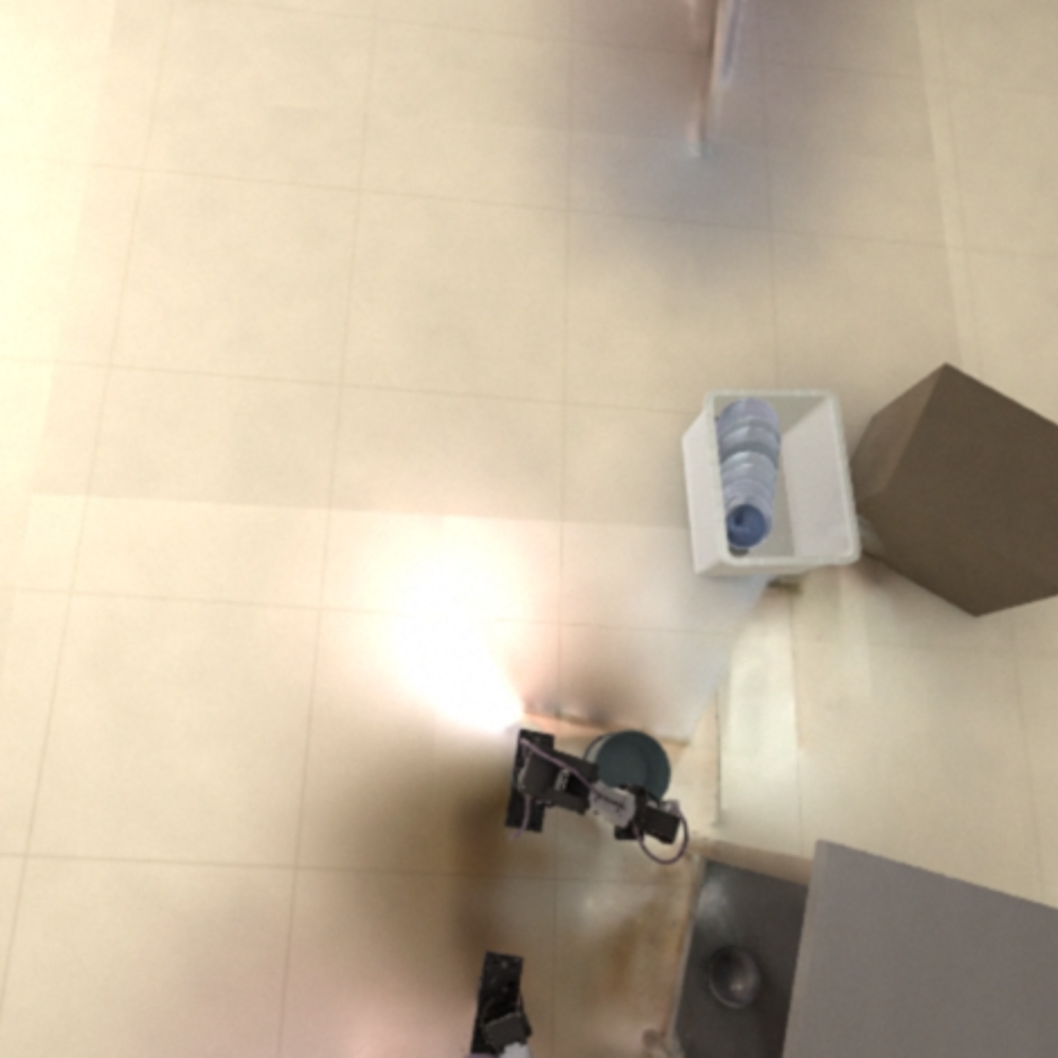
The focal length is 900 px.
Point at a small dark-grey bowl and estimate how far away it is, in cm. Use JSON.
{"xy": [739, 987], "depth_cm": 190.4}
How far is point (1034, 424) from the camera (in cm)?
216.7
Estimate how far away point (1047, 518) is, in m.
2.102
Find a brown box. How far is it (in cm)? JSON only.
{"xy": [948, 464], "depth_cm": 211.6}
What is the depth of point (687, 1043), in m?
1.871
